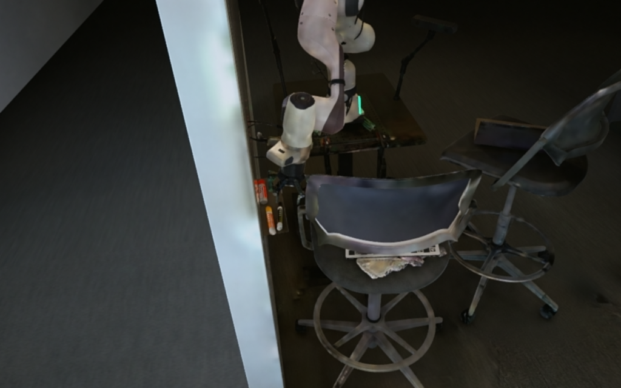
[request] Can you tell if the spot at pixel x=223, y=350 is more than 3 m away from the camera?
1: Yes
2: No
[reply] 2
[request] Could you work out the distance between the gray office chair at x=330, y=213 and the spot at pixel x=223, y=350?
1: 1.11 m
2: 0.26 m
3: 2.30 m
4: 0.53 m
[reply] 1
[request] So how far away from us is the dark rectangular slab at x=494, y=134 in this picture?
1: 1.11 m
2: 0.70 m
3: 2.84 m
4: 1.78 m
[reply] 4
